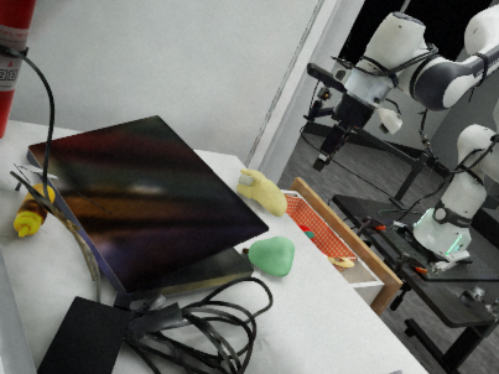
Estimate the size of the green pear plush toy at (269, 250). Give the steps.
True span ≈ 7.6 cm
Edge pixels: (256, 241), (292, 265)
Span in pixels = √((292 - 256)² + (265 - 241)²) = 43 px
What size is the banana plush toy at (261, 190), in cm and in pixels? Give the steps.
True span ≈ 12.2 cm
Edge pixels: (240, 176), (287, 207)
Span in pixels = √((287 - 240)² + (207 - 176)²) = 56 px
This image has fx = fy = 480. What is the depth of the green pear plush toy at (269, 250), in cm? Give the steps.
Depth = focal length · true span / span in pixels = 480 · 7.6 / 43 = 84.8 cm
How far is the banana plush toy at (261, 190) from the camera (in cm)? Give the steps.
Depth = focal length · true span / span in pixels = 480 · 12.2 / 56 = 104.6 cm
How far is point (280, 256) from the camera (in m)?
0.821
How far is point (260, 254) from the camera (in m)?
0.829
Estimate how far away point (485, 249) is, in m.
1.924
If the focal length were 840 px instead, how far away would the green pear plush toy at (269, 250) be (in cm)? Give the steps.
Depth = focal length · true span / span in pixels = 840 · 7.6 / 43 = 148.5 cm
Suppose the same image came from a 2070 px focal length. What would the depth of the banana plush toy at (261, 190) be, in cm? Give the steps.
Depth = focal length · true span / span in pixels = 2070 · 12.2 / 56 = 451.0 cm
